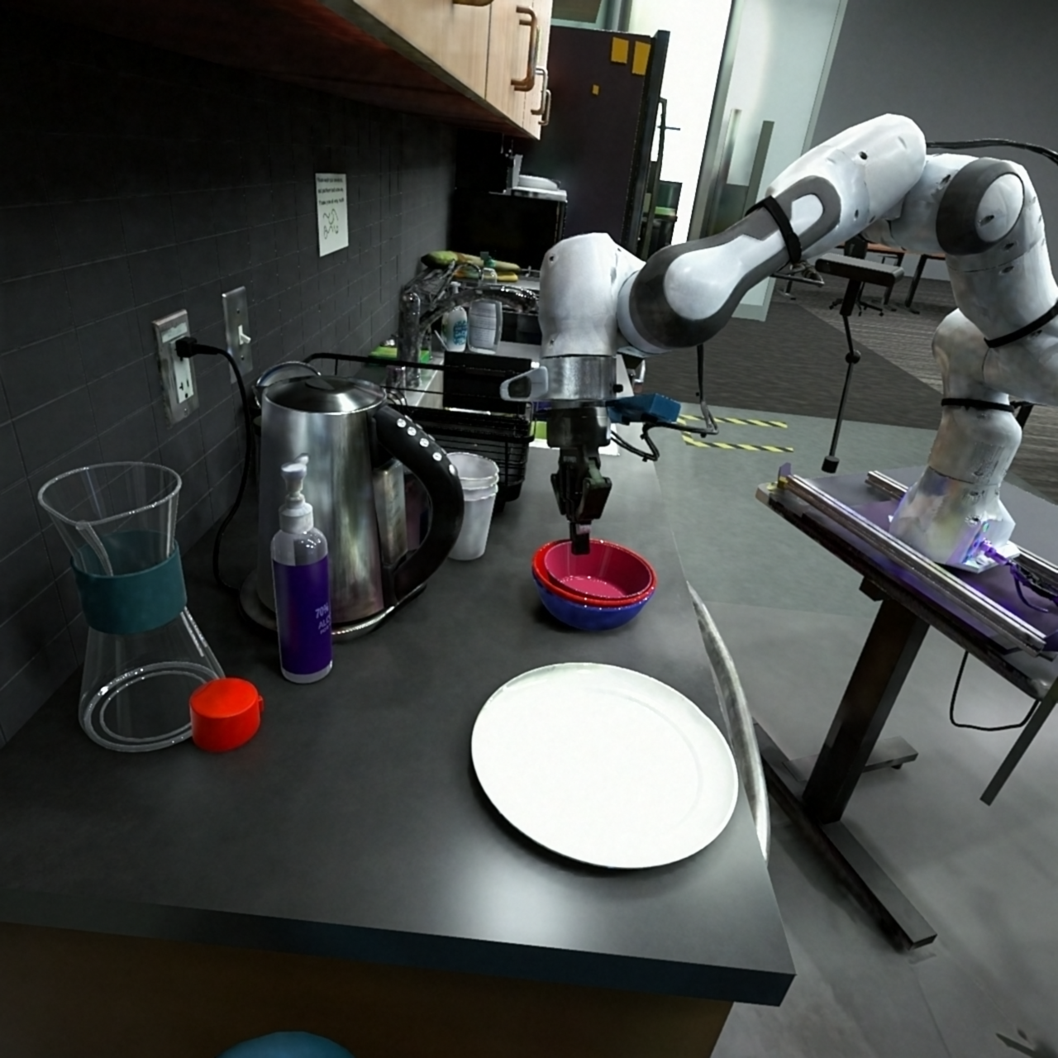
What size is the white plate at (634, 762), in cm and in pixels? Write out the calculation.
Real span ≈ 22.3 cm
Edges: (475, 722), (733, 808)
Span in pixels = √((733 − 475)² + (808 − 722)²) = 272 px
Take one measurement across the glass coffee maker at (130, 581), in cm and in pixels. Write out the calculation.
Real span ≈ 23.0 cm
Edges: (108, 463), (161, 748)
Span in pixels = √((161 − 108)² + (748 − 463)²) = 290 px
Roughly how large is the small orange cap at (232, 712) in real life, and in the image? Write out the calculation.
Real span ≈ 6.1 cm
Edges: (190, 717), (262, 710)
Span in pixels = √((262 − 190)² + (717 − 710)²) = 72 px
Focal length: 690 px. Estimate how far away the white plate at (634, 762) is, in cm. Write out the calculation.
Depth = focal length × real span / span in pixels = 690 × 22.3 / 272 = 56.6 cm
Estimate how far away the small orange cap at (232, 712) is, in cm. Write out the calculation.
Depth = focal length × real span / span in pixels = 690 × 6.1 / 72 = 58.5 cm
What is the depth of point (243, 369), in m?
0.914
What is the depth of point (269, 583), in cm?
69.2
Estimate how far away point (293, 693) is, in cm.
63.3
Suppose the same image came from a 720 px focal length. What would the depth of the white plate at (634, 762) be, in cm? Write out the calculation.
Depth = focal length × real span / span in pixels = 720 × 22.3 / 272 = 59.0 cm
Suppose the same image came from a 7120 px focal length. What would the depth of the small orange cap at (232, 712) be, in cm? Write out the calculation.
Depth = focal length × real span / span in pixels = 7120 × 6.1 / 72 = 603.2 cm
